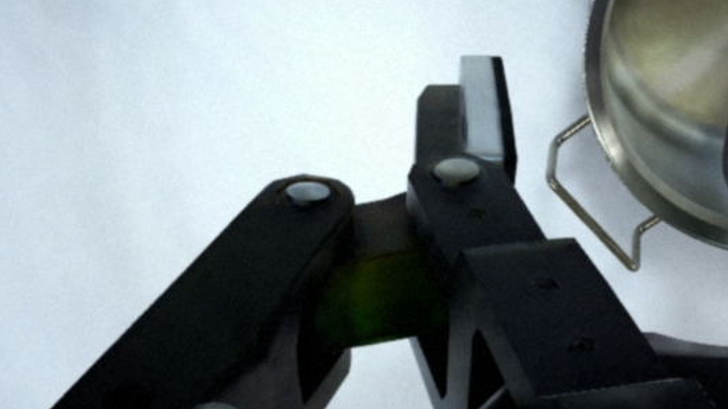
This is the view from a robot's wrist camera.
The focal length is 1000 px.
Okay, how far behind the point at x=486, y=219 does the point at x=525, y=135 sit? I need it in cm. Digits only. 13.7
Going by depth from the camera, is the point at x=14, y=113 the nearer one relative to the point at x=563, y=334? nope
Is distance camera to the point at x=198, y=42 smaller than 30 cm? yep
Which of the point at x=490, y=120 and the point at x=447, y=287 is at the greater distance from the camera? point at x=490, y=120
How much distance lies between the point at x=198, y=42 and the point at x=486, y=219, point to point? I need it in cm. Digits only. 14.7
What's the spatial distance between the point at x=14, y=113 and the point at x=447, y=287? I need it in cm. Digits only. 18.2
